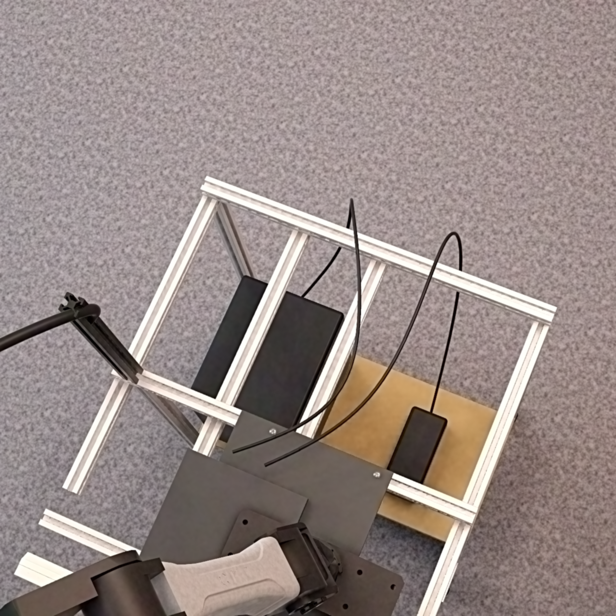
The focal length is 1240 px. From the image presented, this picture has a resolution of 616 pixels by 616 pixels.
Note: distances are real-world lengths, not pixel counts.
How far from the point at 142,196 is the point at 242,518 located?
0.96m

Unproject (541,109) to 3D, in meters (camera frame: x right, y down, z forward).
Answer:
(0.417, -0.354, 2.214)

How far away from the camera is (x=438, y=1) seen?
2.29 metres

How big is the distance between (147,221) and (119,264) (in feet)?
0.31

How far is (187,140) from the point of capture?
225.3 centimetres

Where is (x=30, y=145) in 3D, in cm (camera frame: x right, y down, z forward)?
(-51.0, -29.8, 227.6)

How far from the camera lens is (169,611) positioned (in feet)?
3.49

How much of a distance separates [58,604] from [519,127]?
1447mm

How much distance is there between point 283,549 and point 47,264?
3.599 ft

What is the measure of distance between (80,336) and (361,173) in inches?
22.52

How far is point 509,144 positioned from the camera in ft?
7.21

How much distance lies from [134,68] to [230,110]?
0.20m

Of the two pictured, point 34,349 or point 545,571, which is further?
point 34,349

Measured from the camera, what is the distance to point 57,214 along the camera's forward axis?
2.23 metres

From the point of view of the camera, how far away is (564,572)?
6.479ft

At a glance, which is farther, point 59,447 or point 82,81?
point 82,81

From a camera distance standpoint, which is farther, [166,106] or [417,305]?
[166,106]

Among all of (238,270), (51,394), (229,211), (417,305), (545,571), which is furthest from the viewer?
(51,394)

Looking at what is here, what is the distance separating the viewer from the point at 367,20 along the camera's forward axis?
2.29m

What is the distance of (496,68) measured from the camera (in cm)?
224.5

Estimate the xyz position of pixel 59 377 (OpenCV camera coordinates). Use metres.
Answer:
(-0.428, 0.119, 2.140)

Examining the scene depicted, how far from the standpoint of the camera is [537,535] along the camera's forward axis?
1995 mm

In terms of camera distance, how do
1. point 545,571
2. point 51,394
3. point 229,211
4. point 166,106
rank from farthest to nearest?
point 166,106, point 51,394, point 545,571, point 229,211
